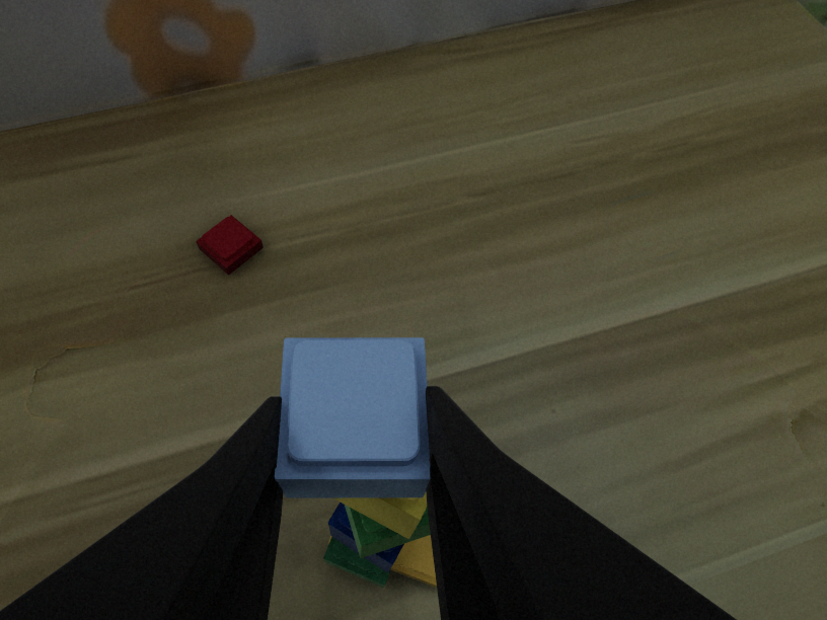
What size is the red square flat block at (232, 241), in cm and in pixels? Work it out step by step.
Physical span ≈ 3.3 cm
Opposite edges: (210, 259), (248, 229)
Apparent span = √((248 - 210)² + (259 - 229)²) = 48 px
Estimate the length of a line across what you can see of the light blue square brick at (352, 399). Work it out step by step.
Physical span ≈ 3.5 cm
Opposite edges: (352, 338), (352, 497)
Apparent span = 497 - 338 = 159 px
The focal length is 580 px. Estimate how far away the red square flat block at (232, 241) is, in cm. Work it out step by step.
Distance = focal length · physical span / apparent span = 580 · 3.3 / 48 = 39.9 cm
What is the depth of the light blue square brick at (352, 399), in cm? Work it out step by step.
Distance = focal length · physical span / apparent span = 580 · 3.5 / 159 = 12.8 cm
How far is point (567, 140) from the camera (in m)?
0.453
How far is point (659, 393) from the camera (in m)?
0.354
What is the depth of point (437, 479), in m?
0.114
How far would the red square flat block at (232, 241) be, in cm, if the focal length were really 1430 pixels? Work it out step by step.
Distance = focal length · physical span / apparent span = 1430 · 3.3 / 48 = 98.3 cm
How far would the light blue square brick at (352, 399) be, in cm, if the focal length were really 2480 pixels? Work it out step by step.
Distance = focal length · physical span / apparent span = 2480 · 3.5 / 159 = 54.6 cm
